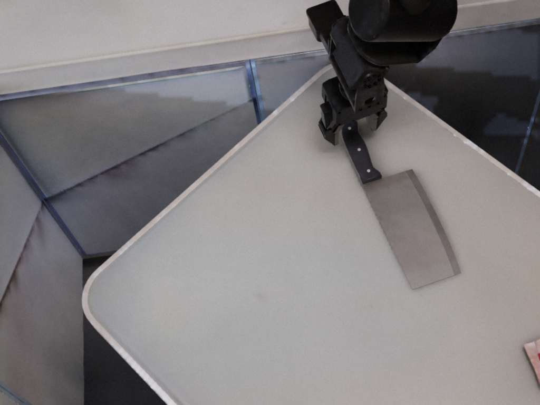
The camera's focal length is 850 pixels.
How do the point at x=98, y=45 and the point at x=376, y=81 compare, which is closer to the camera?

The point at x=376, y=81

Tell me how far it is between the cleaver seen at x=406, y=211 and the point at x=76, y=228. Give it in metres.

Approx. 0.83 metres

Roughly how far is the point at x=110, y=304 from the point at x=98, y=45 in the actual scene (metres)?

Approx. 0.41 metres

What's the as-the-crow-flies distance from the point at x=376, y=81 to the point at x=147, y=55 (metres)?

Approx. 0.41 metres

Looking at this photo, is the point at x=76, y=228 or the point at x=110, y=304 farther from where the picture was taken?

The point at x=76, y=228

